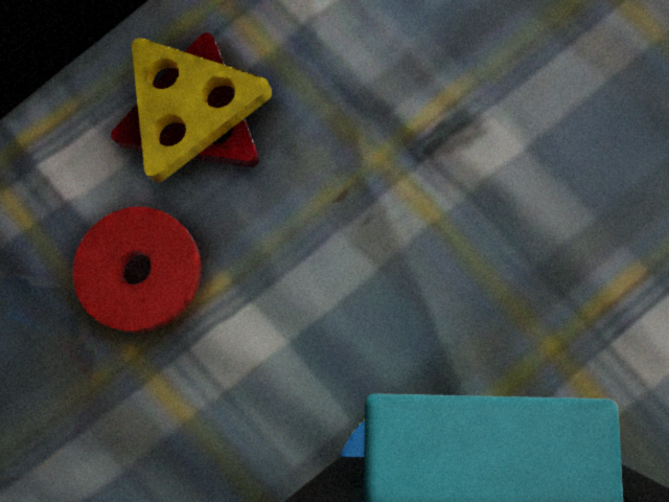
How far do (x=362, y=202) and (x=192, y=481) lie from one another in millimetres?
112

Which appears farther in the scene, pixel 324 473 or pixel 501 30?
pixel 501 30

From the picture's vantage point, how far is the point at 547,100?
28.1 centimetres

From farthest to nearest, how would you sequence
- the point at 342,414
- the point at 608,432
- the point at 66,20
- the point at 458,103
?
the point at 66,20 > the point at 458,103 > the point at 342,414 > the point at 608,432

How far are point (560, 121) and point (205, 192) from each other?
13.1 centimetres

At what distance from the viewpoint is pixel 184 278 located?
0.877 feet

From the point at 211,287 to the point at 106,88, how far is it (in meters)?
0.088

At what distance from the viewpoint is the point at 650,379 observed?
0.258 m

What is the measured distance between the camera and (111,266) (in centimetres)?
27.0

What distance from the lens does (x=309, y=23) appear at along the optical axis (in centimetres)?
29.4

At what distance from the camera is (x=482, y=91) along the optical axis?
284mm

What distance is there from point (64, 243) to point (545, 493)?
0.230 metres

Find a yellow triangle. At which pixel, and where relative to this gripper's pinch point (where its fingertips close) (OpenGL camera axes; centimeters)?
(151, 58), offset (-8.4, 10.3, -16.9)

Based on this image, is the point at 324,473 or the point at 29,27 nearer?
the point at 324,473

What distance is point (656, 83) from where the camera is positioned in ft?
0.921

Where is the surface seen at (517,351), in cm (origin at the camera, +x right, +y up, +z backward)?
(6.2, -3.4, -26.3)

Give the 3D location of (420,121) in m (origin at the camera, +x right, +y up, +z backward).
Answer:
(0.031, 0.047, -0.283)

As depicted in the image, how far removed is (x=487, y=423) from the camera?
0.300 feet

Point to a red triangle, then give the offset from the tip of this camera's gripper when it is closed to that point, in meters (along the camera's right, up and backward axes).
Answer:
[237, 149], offset (-0.052, 0.071, -0.168)
